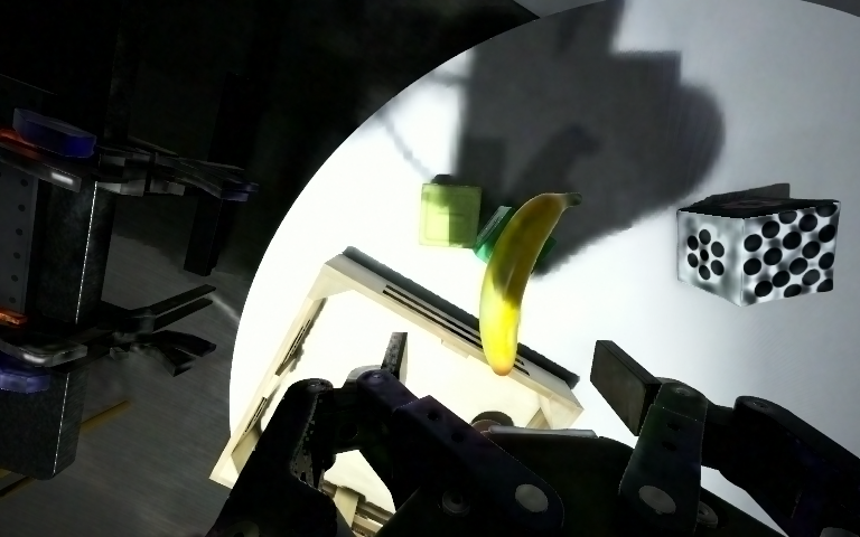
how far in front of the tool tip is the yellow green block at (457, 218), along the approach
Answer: 147 millimeters
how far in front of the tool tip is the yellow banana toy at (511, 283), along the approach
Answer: 108 millimeters
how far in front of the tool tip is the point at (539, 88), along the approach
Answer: 203 millimeters
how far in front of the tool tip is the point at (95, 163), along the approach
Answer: 180 millimeters
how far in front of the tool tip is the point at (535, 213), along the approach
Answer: 117 millimeters
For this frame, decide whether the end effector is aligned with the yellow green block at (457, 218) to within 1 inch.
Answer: no
